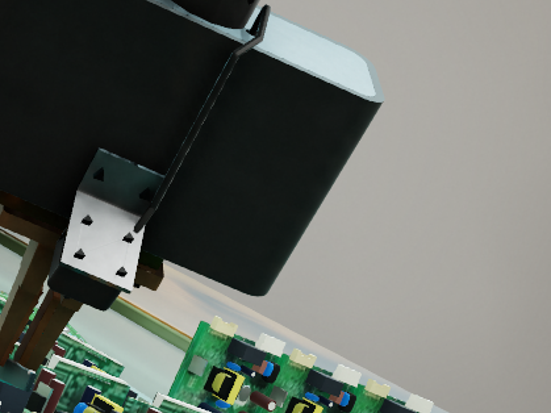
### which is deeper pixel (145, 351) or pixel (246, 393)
Pixel (145, 351).

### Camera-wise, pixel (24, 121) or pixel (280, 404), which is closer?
Pixel (24, 121).

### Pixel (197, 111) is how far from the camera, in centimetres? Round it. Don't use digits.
Eighty-eight centimetres.

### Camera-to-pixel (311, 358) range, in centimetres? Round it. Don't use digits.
One hundred sixty-four centimetres.

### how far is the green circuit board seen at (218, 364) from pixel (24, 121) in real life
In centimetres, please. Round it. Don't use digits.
Seventy-three centimetres.

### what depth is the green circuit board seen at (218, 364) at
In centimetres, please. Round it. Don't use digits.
One hundred sixty centimetres.

